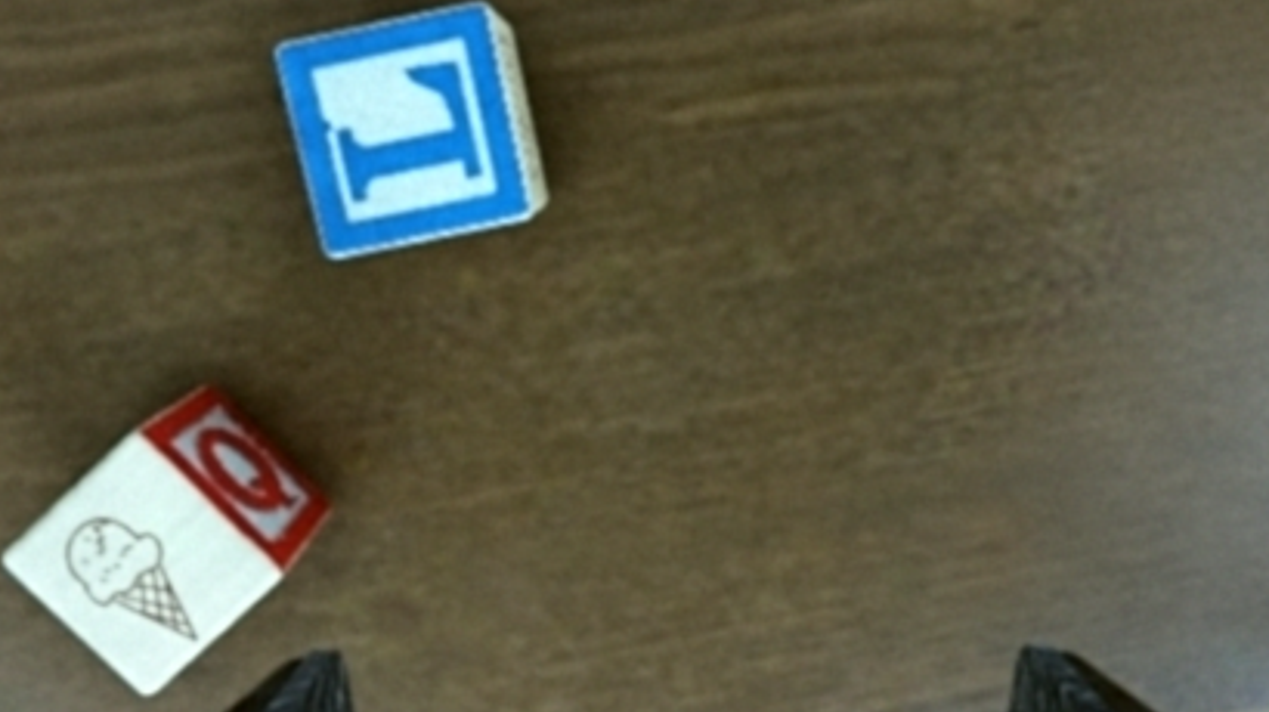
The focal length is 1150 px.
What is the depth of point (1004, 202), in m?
0.19
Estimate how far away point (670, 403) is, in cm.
19.7
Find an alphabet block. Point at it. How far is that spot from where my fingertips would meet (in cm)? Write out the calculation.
Where the fingertips would meet: pixel (679, 711), depth ~ 9.8 cm
Alphabet block: pixel (376, 150), depth ~ 15.9 cm
Forward = object depth - fingertip depth = 15.9 - 9.8 = 6.1 cm
Right of the fingertips ~ -4.0 cm
Down from the fingertips ~ -5.7 cm
Total distance = sqrt(forward**2 + right**2 + down**2) = sqrt(6.1**2 + (-4.0)**2 + (-5.7)**2) = 9.3 cm
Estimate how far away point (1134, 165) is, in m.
0.19
